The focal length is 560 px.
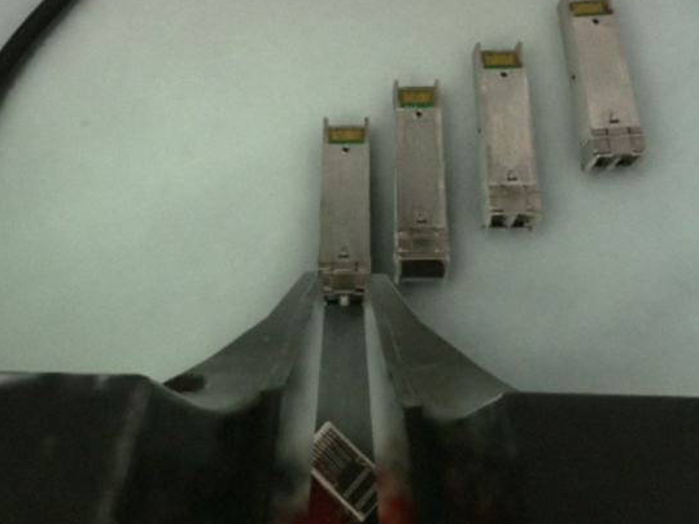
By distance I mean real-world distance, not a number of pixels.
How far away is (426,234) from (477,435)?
0.384 ft

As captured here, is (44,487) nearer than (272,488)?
Yes

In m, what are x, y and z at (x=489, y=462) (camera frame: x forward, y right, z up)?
(0.037, 0.009, -0.013)

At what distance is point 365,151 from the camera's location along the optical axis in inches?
6.36

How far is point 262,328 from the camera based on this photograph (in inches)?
4.04

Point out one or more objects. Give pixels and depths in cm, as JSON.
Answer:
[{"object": "silver transceiver module", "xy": [348, 191], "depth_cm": 15.7}]

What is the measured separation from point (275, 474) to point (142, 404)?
0.040m

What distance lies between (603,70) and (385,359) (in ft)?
0.405

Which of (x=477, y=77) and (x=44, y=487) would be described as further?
(x=477, y=77)

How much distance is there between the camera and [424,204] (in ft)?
0.520

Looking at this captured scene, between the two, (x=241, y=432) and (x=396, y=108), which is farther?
(x=396, y=108)

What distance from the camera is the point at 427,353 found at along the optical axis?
93 millimetres

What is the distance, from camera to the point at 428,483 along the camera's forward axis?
0.062m

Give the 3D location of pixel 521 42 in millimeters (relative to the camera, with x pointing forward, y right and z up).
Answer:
(174, 51, 66)

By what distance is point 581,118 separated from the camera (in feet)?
0.552

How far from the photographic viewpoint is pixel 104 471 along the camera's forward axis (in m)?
0.032

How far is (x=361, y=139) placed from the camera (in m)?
0.167

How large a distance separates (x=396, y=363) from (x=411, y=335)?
1.2 cm
